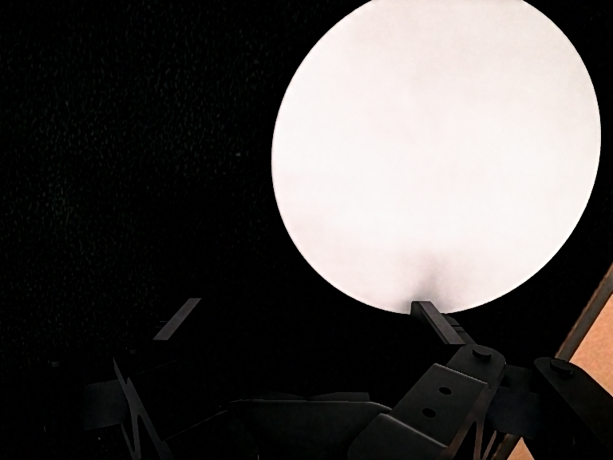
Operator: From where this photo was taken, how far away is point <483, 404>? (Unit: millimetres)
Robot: roughly 79 millimetres
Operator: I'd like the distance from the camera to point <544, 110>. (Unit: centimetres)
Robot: roughly 12.7 centimetres
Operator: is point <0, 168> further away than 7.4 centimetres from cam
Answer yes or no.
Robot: yes
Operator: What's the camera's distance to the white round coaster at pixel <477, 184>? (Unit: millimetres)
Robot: roughly 133 millimetres
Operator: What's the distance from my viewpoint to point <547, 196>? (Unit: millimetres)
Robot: roughly 133 millimetres
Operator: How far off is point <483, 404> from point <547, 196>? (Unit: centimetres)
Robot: roughly 9.3 centimetres
